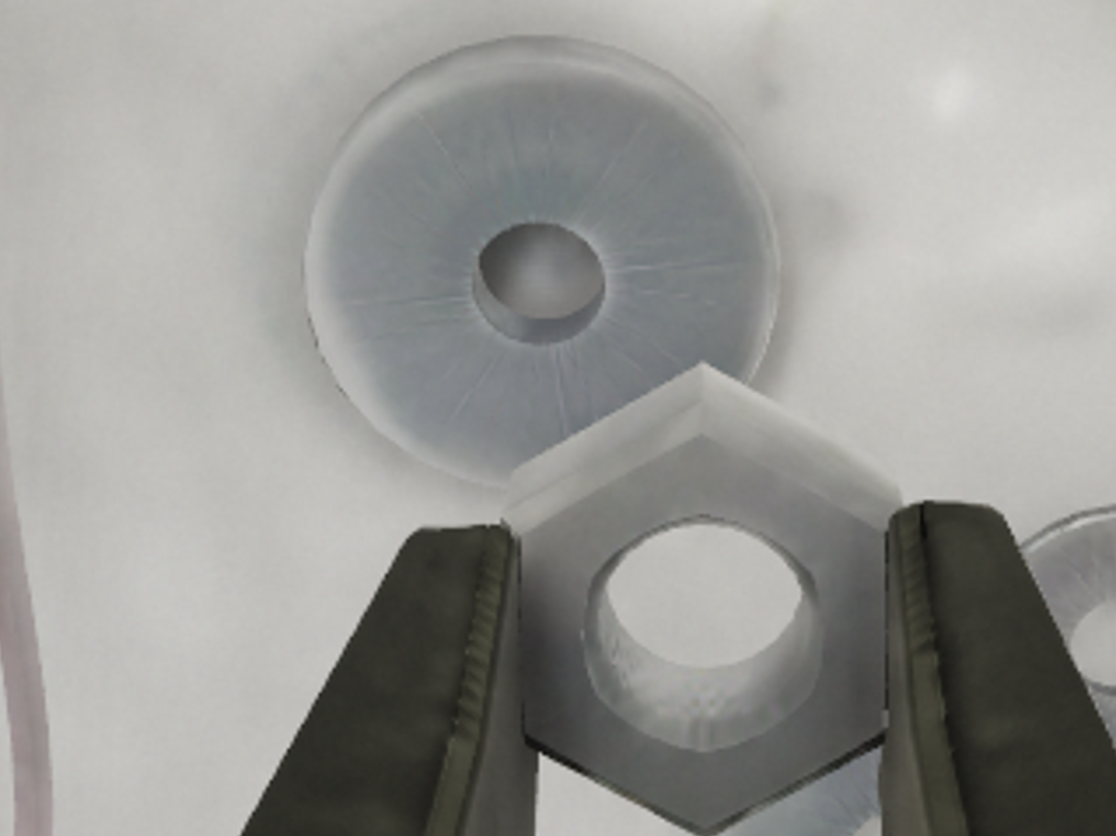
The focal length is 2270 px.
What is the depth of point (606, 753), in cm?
9.9
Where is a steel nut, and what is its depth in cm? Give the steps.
Location: (627, 491)
Edges: (678, 828), (711, 367)
Size in pixels = sqrt((711 - 678)^2 + (828 - 367)^2) = 462 px
Physical size: about 2.0 cm
Distance = focal length * physical size / size in pixels = 2270 * 2.0 / 462 = 9.8 cm
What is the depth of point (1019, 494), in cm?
18.1
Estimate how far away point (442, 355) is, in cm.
17.2
